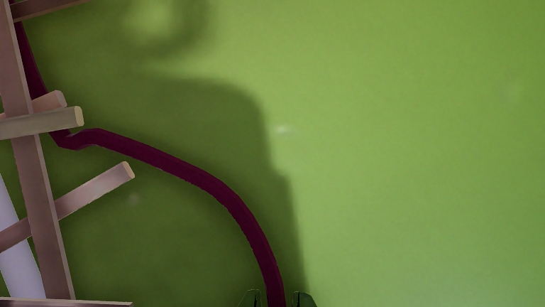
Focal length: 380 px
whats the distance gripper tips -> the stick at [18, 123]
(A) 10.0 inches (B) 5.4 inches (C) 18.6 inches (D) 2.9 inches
(D) 2.9 inches
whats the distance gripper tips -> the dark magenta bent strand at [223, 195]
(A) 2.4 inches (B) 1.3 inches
(B) 1.3 inches
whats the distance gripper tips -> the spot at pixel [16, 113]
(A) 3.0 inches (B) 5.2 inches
(A) 3.0 inches
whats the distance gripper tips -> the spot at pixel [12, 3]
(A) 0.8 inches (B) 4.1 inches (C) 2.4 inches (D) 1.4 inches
(B) 4.1 inches
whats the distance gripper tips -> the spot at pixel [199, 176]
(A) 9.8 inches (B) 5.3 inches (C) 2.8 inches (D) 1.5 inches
(D) 1.5 inches
